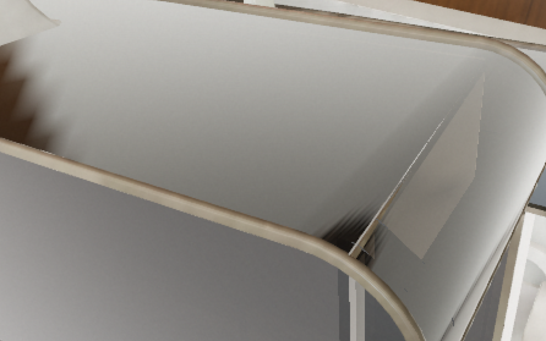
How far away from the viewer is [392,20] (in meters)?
0.25

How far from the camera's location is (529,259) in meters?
0.26

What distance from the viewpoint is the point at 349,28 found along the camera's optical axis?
0.484ft

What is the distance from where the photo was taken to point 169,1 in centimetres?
17.6

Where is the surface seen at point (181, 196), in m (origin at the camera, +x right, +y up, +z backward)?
(-0.012, -0.004, -0.087)

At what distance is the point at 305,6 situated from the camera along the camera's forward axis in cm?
27.5

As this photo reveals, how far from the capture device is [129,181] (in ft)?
0.30

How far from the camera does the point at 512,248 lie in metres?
0.17

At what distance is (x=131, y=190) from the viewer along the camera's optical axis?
9.1 cm

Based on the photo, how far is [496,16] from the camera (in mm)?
946

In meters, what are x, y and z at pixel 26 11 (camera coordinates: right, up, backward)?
(-0.058, 0.038, -0.153)
